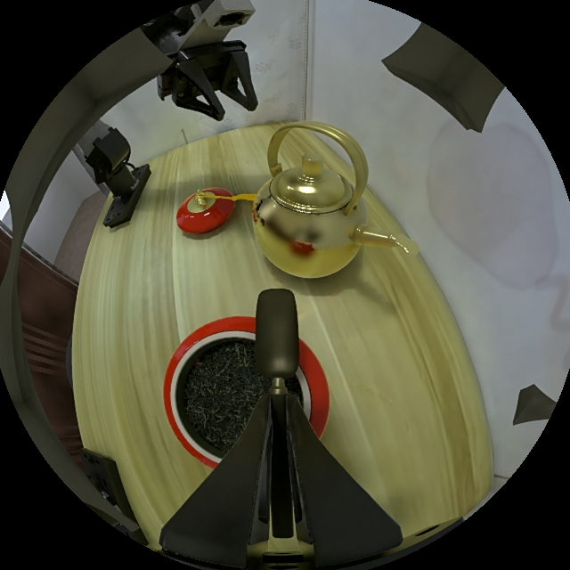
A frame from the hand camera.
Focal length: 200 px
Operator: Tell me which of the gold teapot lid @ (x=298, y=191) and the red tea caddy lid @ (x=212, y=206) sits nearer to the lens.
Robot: gold teapot lid
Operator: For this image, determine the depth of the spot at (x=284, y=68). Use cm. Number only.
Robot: 31.4
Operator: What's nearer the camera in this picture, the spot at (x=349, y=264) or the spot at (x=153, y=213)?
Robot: spot at (x=349, y=264)
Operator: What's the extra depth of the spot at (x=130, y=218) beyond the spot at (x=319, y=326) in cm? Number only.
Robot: 9.6
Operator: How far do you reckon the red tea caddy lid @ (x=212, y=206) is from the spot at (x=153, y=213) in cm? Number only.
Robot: 15.7
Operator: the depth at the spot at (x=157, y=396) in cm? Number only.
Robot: 19.4
